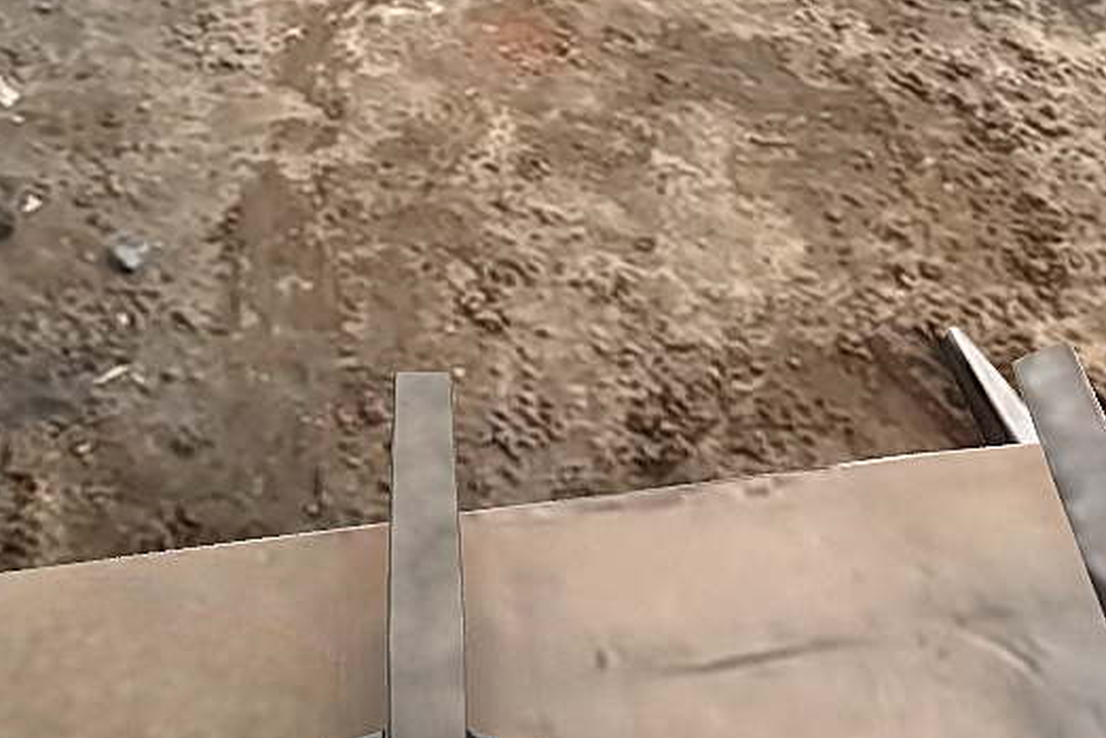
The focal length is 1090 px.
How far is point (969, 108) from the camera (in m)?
0.617
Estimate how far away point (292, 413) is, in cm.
49.2
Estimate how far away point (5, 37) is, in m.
0.604
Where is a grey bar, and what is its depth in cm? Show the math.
Location: (430, 673)
Edges: (387, 613), (464, 613)
Apparent span = 464 − 387 = 77 px
Physical span ≈ 1.7 cm
Distance from the camera = focal length × physical span / apparent span = 1090 × 1.7 / 77 = 24.1 cm
